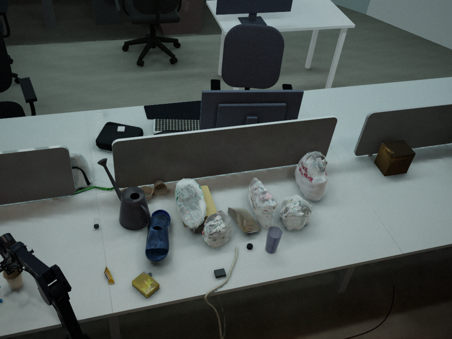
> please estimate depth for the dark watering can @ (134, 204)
~2.22 m
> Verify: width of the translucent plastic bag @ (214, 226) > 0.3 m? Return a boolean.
false
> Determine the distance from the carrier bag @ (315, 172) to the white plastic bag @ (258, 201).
~0.37 m
